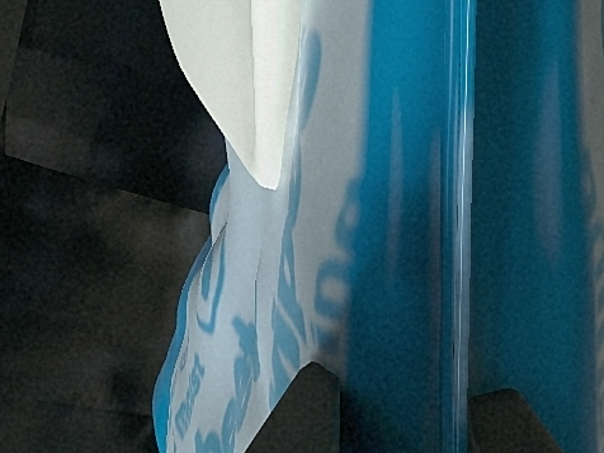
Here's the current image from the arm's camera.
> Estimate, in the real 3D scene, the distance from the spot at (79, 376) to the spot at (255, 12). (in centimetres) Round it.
23 cm
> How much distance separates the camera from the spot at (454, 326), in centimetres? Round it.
9 cm
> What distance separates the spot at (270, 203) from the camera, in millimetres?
154 mm
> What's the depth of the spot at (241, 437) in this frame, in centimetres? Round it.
15 cm
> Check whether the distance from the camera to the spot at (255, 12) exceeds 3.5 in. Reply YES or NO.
YES
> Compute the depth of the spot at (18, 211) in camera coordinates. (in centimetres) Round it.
34 cm
